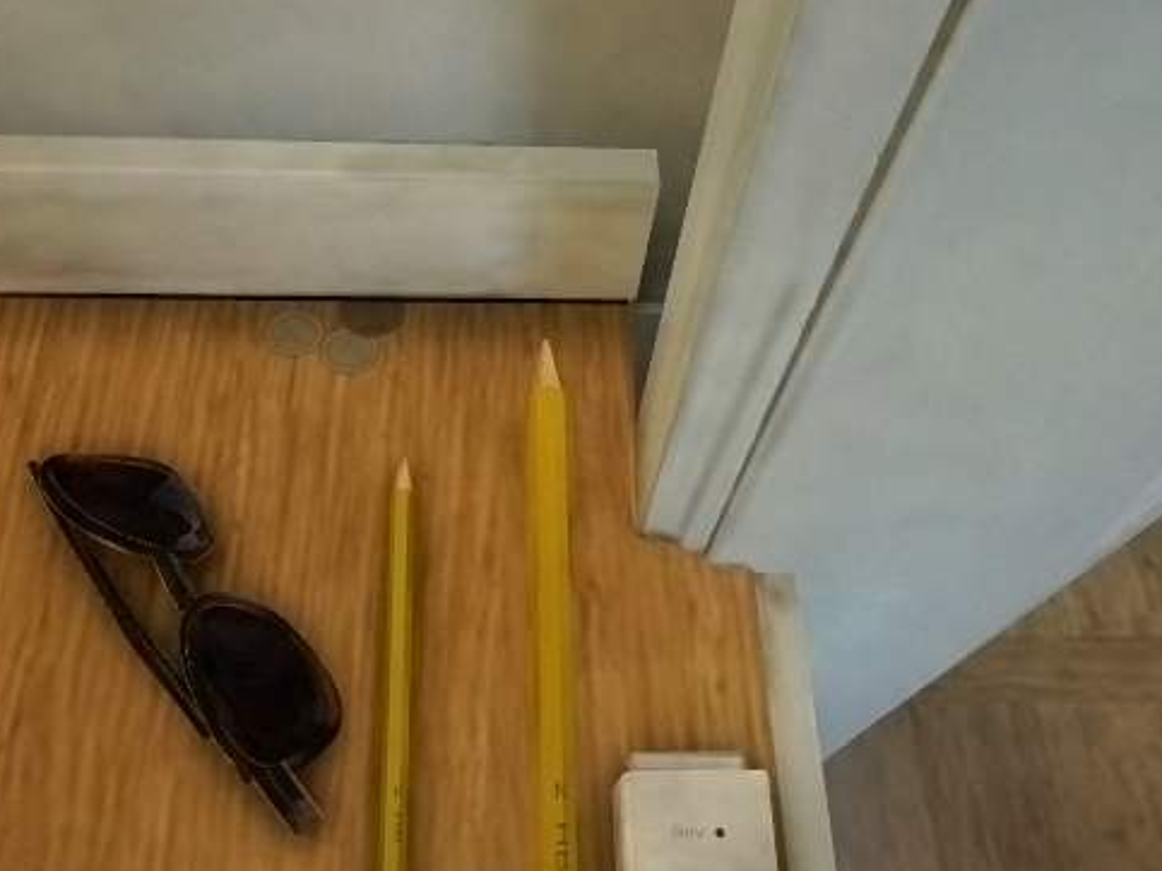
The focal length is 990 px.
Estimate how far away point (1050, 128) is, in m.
0.17
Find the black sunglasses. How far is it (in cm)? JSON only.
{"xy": [253, 718], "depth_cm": 29.0}
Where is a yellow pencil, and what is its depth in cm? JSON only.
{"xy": [554, 800], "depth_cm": 18.1}
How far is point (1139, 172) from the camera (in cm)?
17.8
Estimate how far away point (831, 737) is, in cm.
53.1
